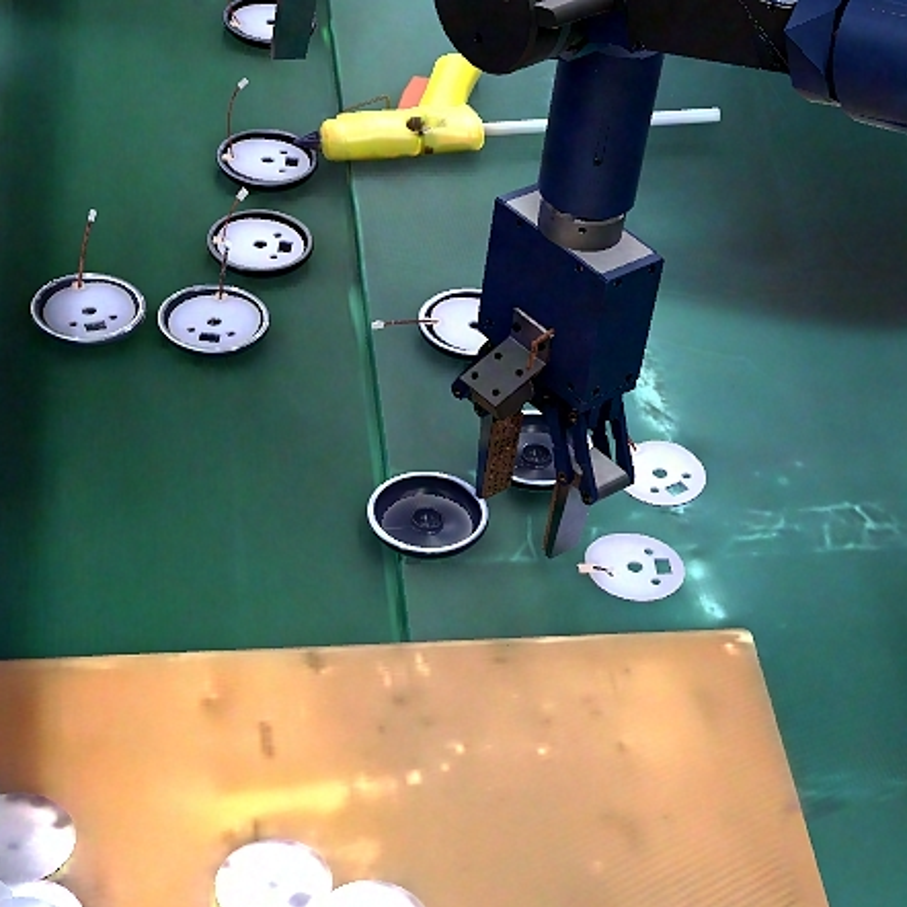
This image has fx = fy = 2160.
The wired disc at 610,569 has a width of 2.2 inches.
